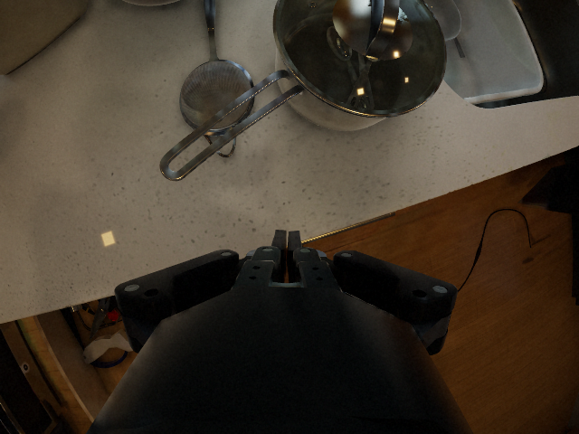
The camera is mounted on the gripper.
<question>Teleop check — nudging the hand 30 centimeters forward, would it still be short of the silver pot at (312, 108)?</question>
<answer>no</answer>
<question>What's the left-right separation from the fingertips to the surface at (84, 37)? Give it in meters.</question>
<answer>Close to 0.290 meters left.</answer>
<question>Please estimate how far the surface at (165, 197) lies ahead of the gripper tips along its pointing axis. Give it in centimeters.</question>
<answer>Approx. 15.8 centimeters.</answer>
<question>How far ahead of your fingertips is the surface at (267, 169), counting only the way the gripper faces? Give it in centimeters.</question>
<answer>Looks like 17.3 centimeters.</answer>
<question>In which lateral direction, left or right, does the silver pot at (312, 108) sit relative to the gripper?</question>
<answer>Pretty sure it's right.</answer>
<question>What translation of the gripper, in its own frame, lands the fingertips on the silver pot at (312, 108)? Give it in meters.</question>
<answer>Move 0.024 meters right, 0.100 meters up and 0.126 meters forward.</answer>
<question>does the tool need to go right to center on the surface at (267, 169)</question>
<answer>no</answer>
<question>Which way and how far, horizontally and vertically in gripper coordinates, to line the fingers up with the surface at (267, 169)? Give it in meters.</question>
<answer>To center the surface at (267, 169) on the tool axis, the gripper moves 0.024 meters left and 0.035 meters up.</answer>
